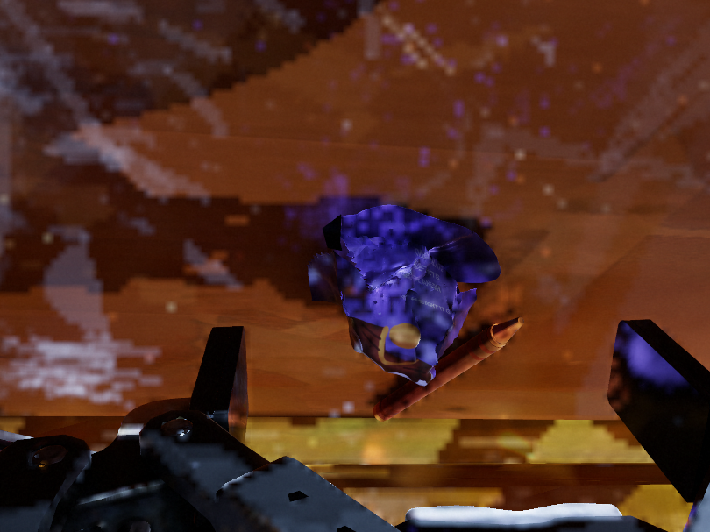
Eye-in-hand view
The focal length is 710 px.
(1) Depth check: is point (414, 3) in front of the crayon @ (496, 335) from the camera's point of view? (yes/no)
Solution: Yes.
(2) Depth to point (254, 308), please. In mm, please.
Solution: That's 217 mm.
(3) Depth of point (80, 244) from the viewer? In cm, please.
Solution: Its depth is about 18.2 cm.
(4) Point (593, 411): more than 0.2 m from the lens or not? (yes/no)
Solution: Yes.
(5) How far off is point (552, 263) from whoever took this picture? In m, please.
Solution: Around 0.204 m.
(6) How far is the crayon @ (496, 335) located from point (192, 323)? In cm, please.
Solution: Best guess: 9.8 cm.
